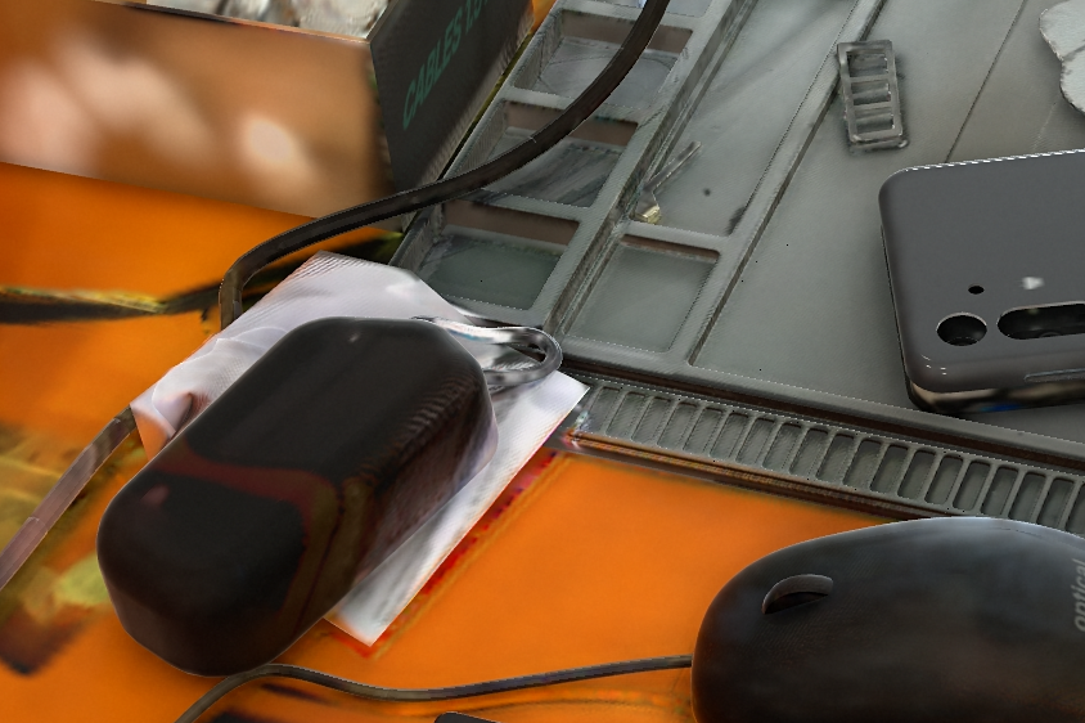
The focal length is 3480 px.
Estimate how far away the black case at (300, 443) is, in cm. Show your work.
Real size ≈ 5.4 cm
Opposite edges: (239, 378), (398, 547)
Apparent size = √((398 − 239)² + (547 − 378)²) = 232 px
Distance from the camera = focal length × real size / apparent size = 3480 × 5.4 / 232 = 81.0 cm
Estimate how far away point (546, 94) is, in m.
0.909
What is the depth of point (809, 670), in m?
0.724
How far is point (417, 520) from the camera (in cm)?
79.8
